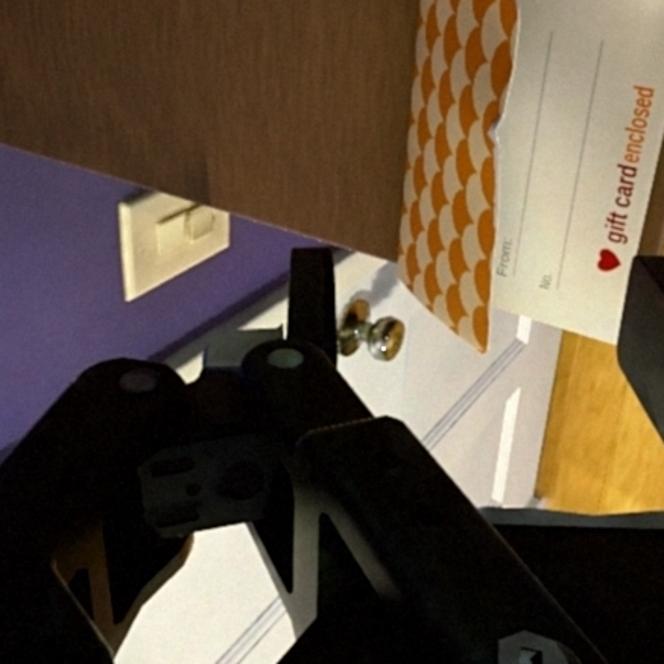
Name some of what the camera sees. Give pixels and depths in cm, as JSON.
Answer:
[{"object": "gift card envelope", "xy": [520, 190], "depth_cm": 24.8}]

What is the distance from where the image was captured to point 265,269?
34.73 inches

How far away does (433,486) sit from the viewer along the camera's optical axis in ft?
0.298

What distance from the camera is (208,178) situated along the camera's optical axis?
30.8 centimetres

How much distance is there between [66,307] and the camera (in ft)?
2.196

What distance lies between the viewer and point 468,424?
158.5 centimetres

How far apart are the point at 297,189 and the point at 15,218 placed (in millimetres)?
370

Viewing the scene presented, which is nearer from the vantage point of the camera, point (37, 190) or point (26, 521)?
point (26, 521)

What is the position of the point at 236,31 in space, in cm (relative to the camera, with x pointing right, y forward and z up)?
(-2.9, 27.8, 9.0)

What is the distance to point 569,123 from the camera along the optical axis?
23.3 cm

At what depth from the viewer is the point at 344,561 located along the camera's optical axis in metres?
0.102

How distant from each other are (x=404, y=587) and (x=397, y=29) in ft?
0.651

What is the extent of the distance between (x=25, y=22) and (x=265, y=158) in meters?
0.106

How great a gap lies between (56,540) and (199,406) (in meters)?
0.033

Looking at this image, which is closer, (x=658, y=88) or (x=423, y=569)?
(x=423, y=569)

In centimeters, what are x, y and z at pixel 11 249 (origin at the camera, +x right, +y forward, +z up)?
(-20.8, 61.0, 5.3)

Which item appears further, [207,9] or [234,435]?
[207,9]

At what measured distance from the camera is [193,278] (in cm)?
79.0
